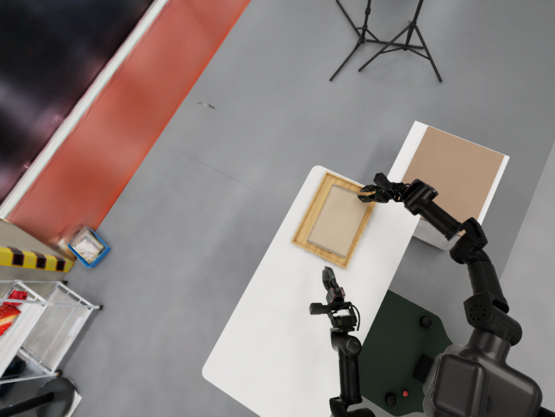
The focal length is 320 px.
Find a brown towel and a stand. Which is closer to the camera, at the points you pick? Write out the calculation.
Brown towel: pixel (337, 209), depth ≈ 164.5 cm
Stand: pixel (333, 76), depth ≈ 277.9 cm
Depths: 164.5 < 277.9
Closer: brown towel
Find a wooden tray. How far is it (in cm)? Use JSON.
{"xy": [316, 207], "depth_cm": 167.4}
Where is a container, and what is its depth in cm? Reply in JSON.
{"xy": [99, 244], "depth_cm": 258.0}
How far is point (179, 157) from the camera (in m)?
2.778
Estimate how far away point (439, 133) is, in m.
2.049
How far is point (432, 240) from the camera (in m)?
2.222
